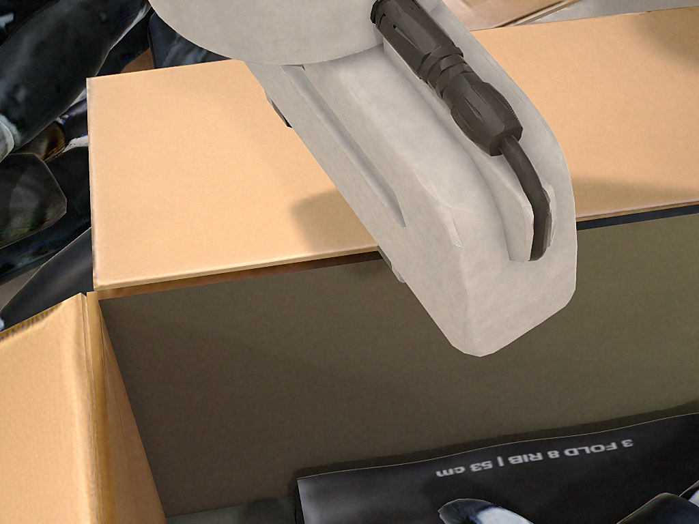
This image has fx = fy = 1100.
The surface at x=267, y=211 has a depth from the camera of 47.7 cm.
Of the two, the surface at x=238, y=351 and the surface at x=286, y=493, the one nearest the camera is the surface at x=238, y=351.
The segment joining the surface at x=267, y=211 and the surface at x=510, y=37 has a length of 20.6 cm.
Between the surface at x=115, y=292 and the surface at x=510, y=37, the one closer to the camera is the surface at x=115, y=292.
The real-world distance between the surface at x=286, y=493 and the surface at x=238, y=351 is approximately 18.0 cm.
The real-world distance between the surface at x=521, y=338 and the surface at x=134, y=140 is approximately 21.0 cm.
